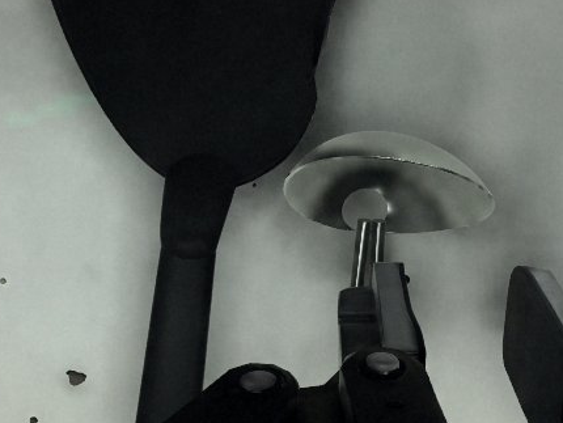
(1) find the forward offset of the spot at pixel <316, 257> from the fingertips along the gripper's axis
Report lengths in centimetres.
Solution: 0.6 centimetres.
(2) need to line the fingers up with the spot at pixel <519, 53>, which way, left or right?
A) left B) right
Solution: B)
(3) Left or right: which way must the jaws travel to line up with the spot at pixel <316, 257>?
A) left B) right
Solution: A)
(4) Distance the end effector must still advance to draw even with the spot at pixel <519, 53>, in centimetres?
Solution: 1.0 centimetres.
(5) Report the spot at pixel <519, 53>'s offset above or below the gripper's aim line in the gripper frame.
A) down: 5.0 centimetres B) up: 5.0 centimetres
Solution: B)
